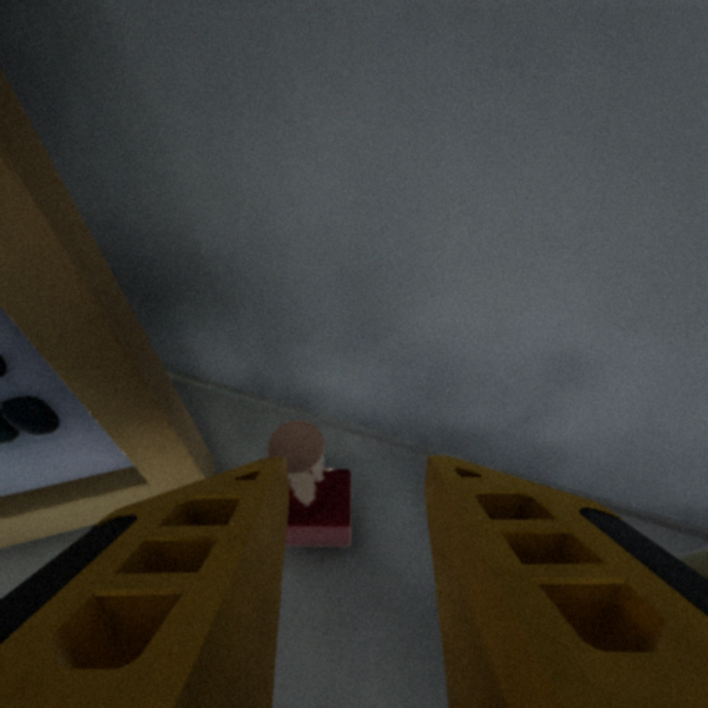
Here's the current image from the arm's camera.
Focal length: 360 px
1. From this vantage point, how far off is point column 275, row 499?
Approx. 7.6 centimeters
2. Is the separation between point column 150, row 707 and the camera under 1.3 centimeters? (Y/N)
N
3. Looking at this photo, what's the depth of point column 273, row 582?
Approx. 7.1 centimeters
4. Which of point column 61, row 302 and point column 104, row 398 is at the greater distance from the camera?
Point column 104, row 398
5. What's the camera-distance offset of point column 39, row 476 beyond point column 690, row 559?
Approx. 5.5 centimeters
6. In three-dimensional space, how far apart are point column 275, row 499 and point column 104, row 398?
Approx. 7.5 centimeters
